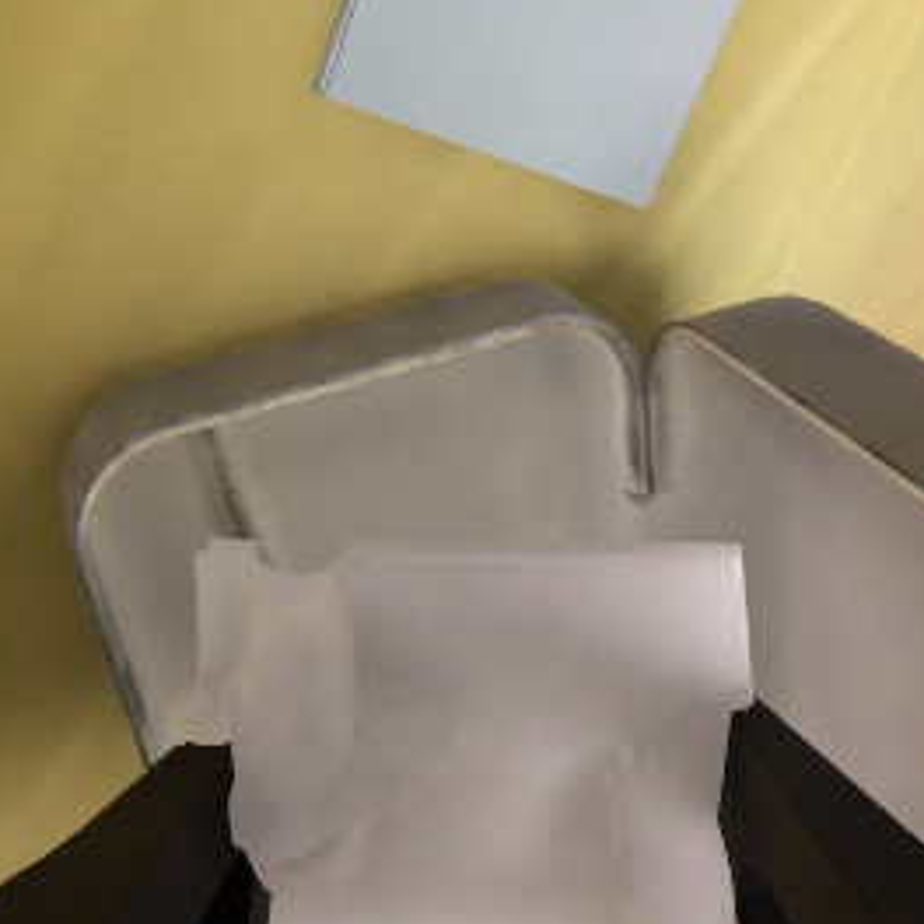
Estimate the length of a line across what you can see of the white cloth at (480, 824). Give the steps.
True span: about 4.1 cm
Edges: (231, 821), (717, 828)
Span in the image = sqrt((717 - 231)^2 + (828 - 821)^2) = 486 px
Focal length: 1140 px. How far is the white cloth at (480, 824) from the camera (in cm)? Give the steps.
Depth = focal length * true span / span in the image = 1140 * 4.1 / 486 = 9.6 cm
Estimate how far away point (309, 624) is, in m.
0.091
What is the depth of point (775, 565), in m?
0.141
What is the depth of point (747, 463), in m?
0.134
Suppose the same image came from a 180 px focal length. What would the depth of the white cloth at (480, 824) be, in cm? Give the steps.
Depth = focal length * true span / span in the image = 180 * 4.1 / 486 = 1.5 cm
